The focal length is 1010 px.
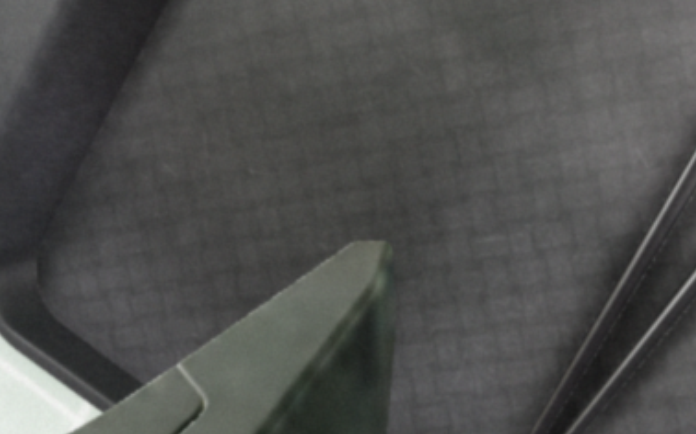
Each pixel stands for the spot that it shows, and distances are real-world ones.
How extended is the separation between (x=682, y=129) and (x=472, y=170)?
0.216 ft

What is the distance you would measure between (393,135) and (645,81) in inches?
3.19

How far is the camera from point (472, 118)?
315mm

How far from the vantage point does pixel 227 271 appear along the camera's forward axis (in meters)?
0.351

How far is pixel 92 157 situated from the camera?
0.363m

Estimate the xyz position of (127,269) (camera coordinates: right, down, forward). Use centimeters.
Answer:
(-7.5, 1.8, 36.4)

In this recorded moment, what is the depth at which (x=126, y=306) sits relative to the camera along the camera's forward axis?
0.366m

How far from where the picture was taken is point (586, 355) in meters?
0.307

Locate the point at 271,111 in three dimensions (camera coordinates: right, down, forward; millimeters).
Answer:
(-24, -35, 338)

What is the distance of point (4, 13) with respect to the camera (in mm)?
332

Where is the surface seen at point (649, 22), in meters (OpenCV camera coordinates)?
(0.089, -0.058, 0.292)

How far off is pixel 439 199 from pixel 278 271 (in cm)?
6.1

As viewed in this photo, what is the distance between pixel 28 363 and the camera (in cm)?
38.9

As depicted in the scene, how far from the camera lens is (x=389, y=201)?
1.076ft

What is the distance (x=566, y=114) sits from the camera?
11.99 inches
